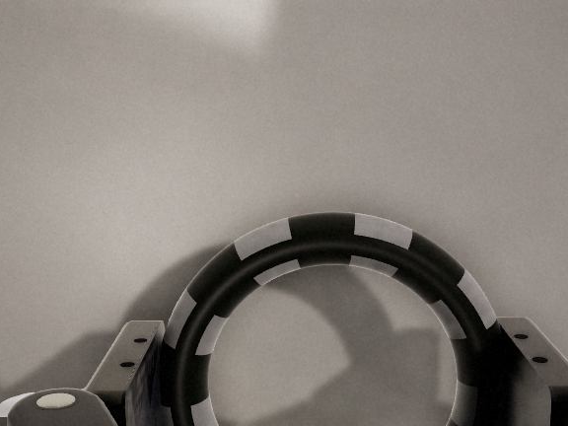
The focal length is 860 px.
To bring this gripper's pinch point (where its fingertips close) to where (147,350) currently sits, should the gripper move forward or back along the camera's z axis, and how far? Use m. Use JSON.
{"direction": "back", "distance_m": 0.024}

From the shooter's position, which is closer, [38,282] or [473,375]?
[473,375]

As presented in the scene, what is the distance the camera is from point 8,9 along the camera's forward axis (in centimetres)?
16.1

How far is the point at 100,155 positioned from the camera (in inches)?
6.56

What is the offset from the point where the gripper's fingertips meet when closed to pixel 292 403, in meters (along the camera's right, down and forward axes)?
(-0.007, 0.011, 0.020)

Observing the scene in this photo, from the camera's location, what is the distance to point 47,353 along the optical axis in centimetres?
17.5

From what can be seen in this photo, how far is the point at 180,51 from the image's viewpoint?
16.3 centimetres

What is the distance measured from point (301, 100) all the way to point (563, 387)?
0.07 metres

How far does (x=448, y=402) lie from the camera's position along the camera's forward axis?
178 mm

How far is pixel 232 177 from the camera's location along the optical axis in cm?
16.8

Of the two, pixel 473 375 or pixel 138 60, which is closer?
pixel 473 375

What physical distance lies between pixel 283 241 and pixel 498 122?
0.06 m

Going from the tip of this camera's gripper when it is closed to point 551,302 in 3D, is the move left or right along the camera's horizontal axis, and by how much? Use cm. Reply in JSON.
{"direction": "right", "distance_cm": 4.6}

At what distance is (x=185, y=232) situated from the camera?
170 millimetres

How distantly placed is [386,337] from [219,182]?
46 mm

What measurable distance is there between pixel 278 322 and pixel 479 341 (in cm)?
4.8

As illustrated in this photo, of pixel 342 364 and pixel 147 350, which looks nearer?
pixel 147 350

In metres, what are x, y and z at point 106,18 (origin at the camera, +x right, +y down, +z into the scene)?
(-0.033, -0.037, 0.161)

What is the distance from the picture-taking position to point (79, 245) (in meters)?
0.17

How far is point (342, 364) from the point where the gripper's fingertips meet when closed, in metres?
0.02

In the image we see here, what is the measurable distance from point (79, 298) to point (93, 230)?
1.4 cm

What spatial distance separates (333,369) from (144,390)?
5.6cm

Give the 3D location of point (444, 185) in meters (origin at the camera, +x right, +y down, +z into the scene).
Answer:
(0.032, -0.005, 0.169)

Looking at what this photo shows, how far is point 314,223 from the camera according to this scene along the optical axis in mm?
139

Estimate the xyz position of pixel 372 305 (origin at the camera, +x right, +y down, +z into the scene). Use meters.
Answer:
(0.018, 0.019, 0.174)
